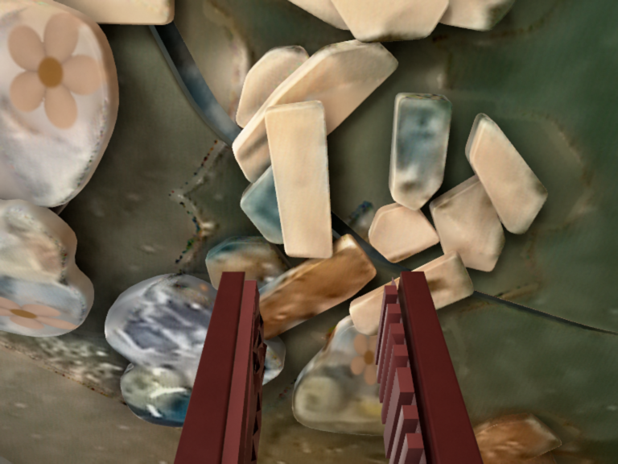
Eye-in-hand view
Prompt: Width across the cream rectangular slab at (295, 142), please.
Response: Approximately 1.3 centimetres.

